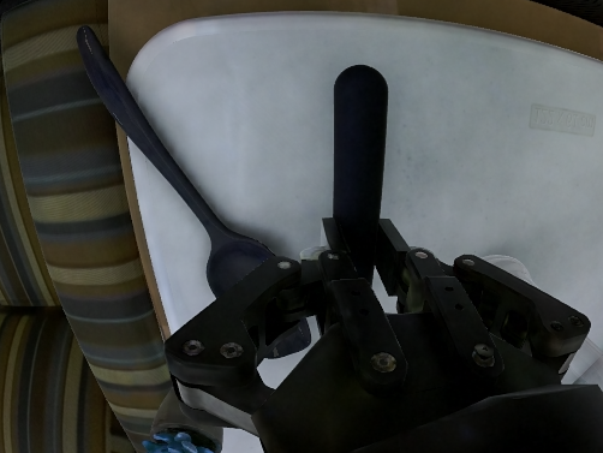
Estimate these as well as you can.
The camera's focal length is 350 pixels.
Query: Guess how far the blue succulent at pixel <169, 425> is from the lens.
[A] 0.320 m
[B] 0.226 m
Result: B
Query: Camera-to-dark spoon at pixel <126, 112> range?
[A] 0.175 m
[B] 0.095 m
[C] 0.320 m
Result: A
Query: what is distance of the spot at <459, 380> to the camera
[A] 0.011 m
[B] 0.074 m
[C] 0.021 m
[D] 0.040 m
Result: B
Query: What's the z-distance of the spot at <270, 405> from the camera?
[A] 0.070 m
[B] 0.048 m
Result: A
Query: What's farther from the viewpoint: the spot at <358, 428> or the spot at <162, 446>?
[A] the spot at <358, 428>
[B] the spot at <162, 446>
Result: B
Query: Could you figure out which of the spot at <547, 355> and the spot at <346, 212> is farther away?
[A] the spot at <547, 355>
[B] the spot at <346, 212>
Result: B
Query: Work out how far the spot at <297, 391> is from the camera's viewpoint.
[A] 0.074 m
[B] 0.116 m
Result: A
Query: What's the as-the-crow-flies distance from the dark spoon at pixel <126, 112> to the blue succulent at pixel <169, 425>?
[A] 0.402 m
[B] 0.222 m
[C] 0.725 m
Result: B
